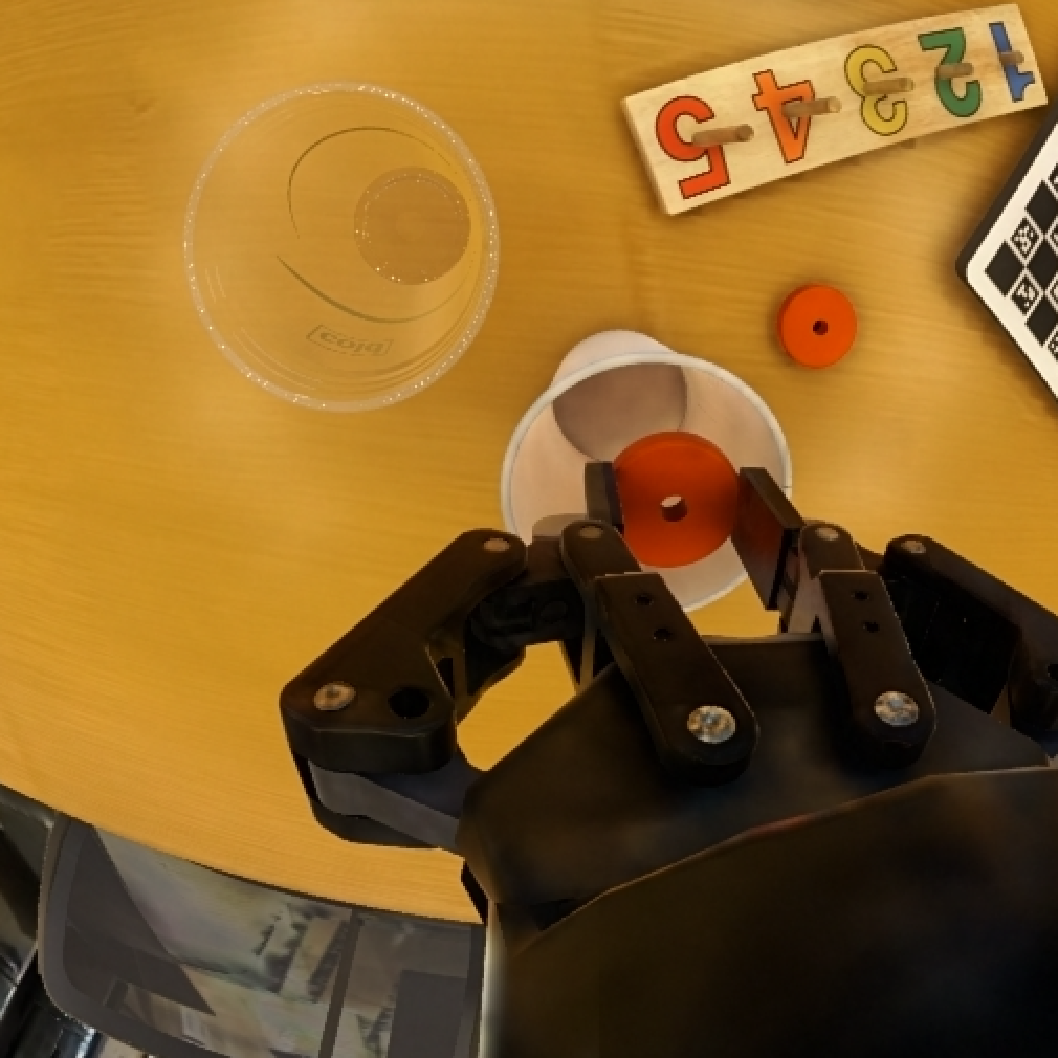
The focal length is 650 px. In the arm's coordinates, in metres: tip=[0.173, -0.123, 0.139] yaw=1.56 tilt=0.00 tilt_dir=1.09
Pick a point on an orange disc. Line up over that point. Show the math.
Orange disc: pixel (830, 306)
Spot straight below the gripper: (628, 378)
Offset right in the picture ≈ 0.090 m
Offset up in the picture ≈ 0.038 m
Picture right, in the arm's axes = (cos(yaw), sin(yaw)) = (cos(1.56), sin(1.56)) = (0.011, 1.000)
Picture up, in the arm's axes = (-sin(yaw), cos(yaw)) = (-1.000, 0.011)
Move = offset right × picture right + offset up × picture up = 0.090 × (0.011, 1.000) + 0.038 × (-1.000, 0.011) = (-0.037, 0.090) m
Target = tip + move = (0.173, -0.123) + (-0.037, 0.090) = (0.136, -0.033) m
Length of the move = √((-0.037)² + 0.090²) = 0.097 m
Already lined up (within 0.02 m)? 0.097 ≥ 0.02, so no
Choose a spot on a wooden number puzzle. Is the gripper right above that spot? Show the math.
Wooden number puzzle: pixel (801, 126)
Spot straight below the gripper: (628, 378)
Offset right in the picture ≈ 0.069 m
Offset up in the picture ≈ 0.116 m
Picture right, in the arm's axes = (cos(yaw), sin(yaw)) = (cos(1.56), sin(1.56)) = (0.011, 1.000)
Picture up, in the arm's axes = (-sin(yaw), cos(yaw)) = (-1.000, 0.011)
Move = offset right × picture right + offset up × picture up = 0.069 × (0.011, 1.000) + 0.116 × (-1.000, 0.011) = (-0.115, 0.070) m
Target = tip + move = (0.173, -0.123) + (-0.115, 0.070) = (0.058, -0.053) m
Length of the move = √((-0.115)² + 0.070²) = 0.135 m
Lined up (within 0.02 m)? 0.135 ≥ 0.02, so no
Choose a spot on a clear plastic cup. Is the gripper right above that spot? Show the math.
Clear plastic cup: pixel (332, 290)
Spot straight below the gripper: (628, 378)
Offset right in the picture ≈ -0.118 m
Offset up in the picture ≈ 0.042 m
Picture right, in the arm's axes = (cos(yaw), sin(yaw)) = (cos(1.56), sin(1.56)) = (0.011, 1.000)
Picture up, in the arm's axes = (-sin(yaw), cos(yaw)) = (-1.000, 0.011)
Move = offset right × picture right + offset up × picture up = -0.118 × (0.011, 1.000) + 0.042 × (-1.000, 0.011) = (-0.043, -0.118) m
Target = tip + move = (0.173, -0.123) + (-0.043, -0.118) = (0.130, -0.241) m
Length of the move = √((-0.043)² + (-0.118)²) = 0.126 m
Lined up (within 0.02 m)? 0.126 ≥ 0.02, so no
